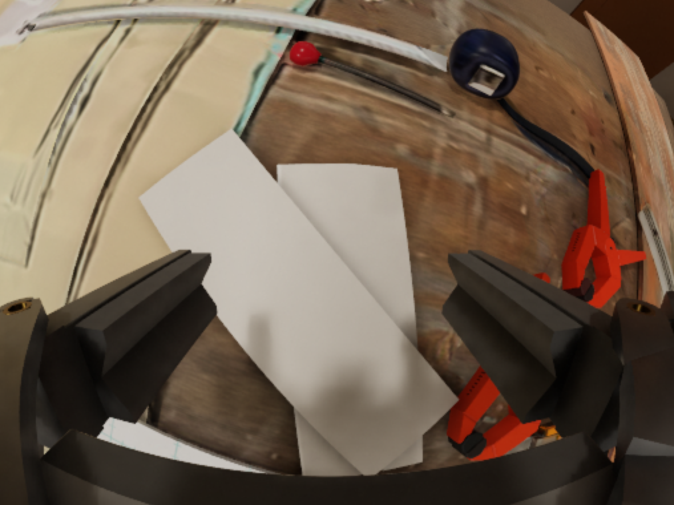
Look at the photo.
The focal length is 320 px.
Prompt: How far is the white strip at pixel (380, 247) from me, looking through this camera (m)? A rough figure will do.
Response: Approximately 0.21m.

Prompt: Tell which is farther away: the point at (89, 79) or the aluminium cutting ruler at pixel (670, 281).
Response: Farther: the aluminium cutting ruler at pixel (670, 281)

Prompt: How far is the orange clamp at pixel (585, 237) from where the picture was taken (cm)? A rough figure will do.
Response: Roughly 22cm.

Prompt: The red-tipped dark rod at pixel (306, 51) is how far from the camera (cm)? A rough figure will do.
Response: Estimated at 22cm.

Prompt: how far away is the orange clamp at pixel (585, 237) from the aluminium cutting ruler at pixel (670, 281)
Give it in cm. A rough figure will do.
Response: 22cm

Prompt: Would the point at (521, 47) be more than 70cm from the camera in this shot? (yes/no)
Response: no

